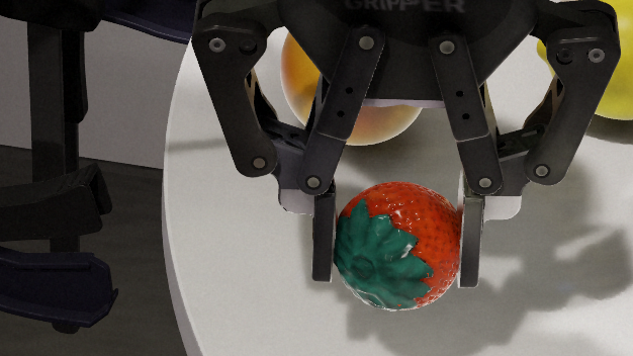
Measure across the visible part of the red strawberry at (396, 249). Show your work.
True size: about 4.4 cm
Endpoints: (396, 181), (396, 310)
Size in the image = 310 - 181 = 129 px
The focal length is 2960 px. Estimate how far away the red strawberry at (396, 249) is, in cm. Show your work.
Depth = focal length * true size / size in the image = 2960 * 4.4 / 129 = 101.0 cm
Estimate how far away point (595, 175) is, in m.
1.17
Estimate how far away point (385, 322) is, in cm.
108.2
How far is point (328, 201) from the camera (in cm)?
99.2
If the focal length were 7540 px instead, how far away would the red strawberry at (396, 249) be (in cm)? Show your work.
Depth = focal length * true size / size in the image = 7540 * 4.4 / 129 = 257.2 cm
